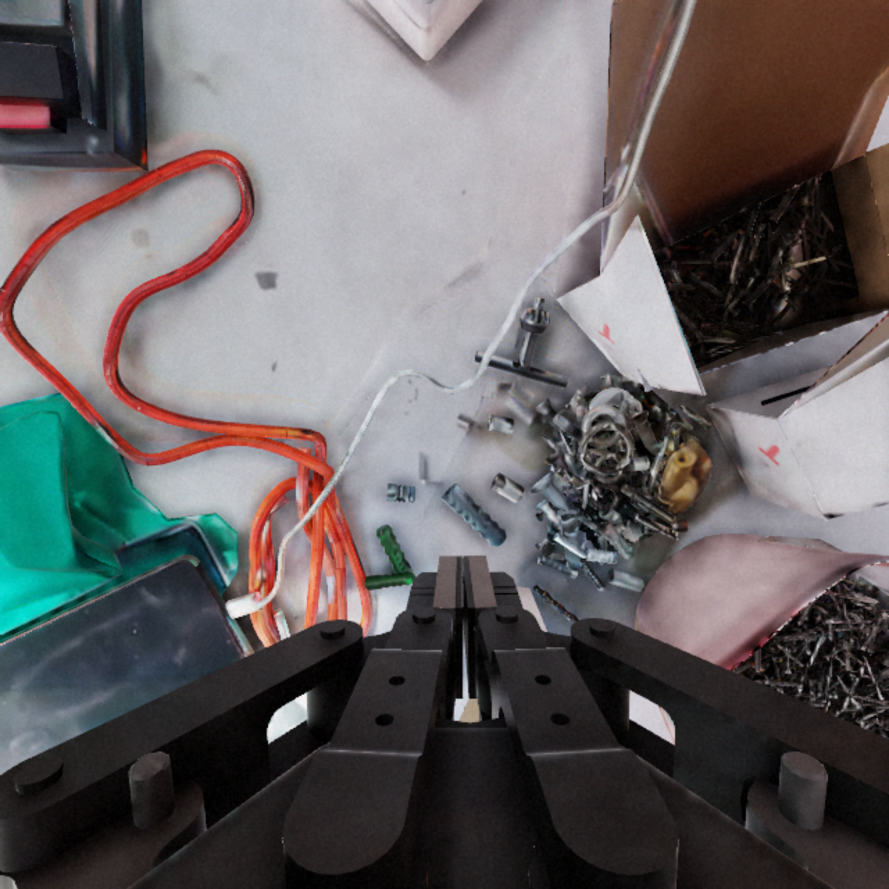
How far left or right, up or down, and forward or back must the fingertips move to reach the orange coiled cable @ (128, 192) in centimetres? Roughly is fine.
Left: 16 cm / up: 15 cm / forward: 12 cm.
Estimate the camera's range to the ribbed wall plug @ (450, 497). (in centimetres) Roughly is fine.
28 cm.
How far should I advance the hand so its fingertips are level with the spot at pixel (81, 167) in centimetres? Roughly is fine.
13 cm.
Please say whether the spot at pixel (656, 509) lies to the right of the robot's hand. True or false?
True.
